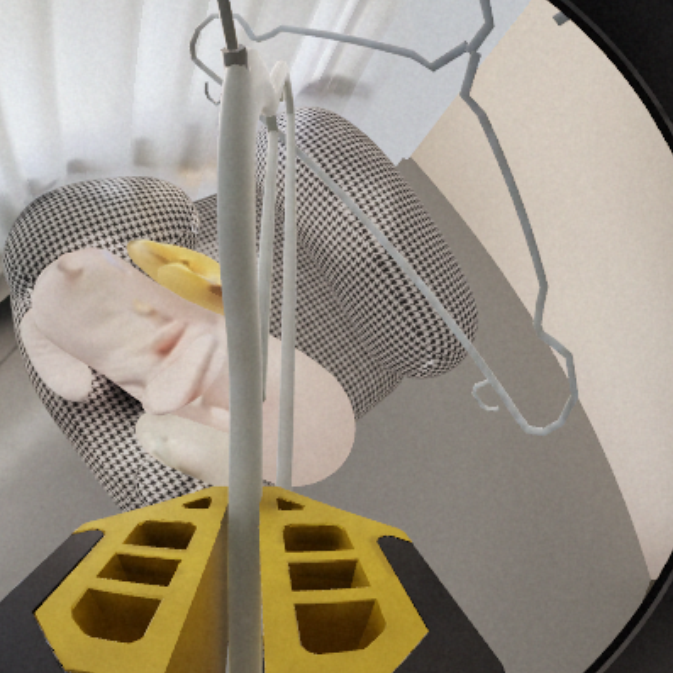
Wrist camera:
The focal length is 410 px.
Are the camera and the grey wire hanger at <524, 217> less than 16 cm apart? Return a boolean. False
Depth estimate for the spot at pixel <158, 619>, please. 3.8 cm.
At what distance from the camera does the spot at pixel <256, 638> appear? 6.9 cm.
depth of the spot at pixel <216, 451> 65.4 cm.
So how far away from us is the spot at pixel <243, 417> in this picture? 7.6 cm.
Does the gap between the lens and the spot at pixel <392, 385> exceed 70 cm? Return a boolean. True
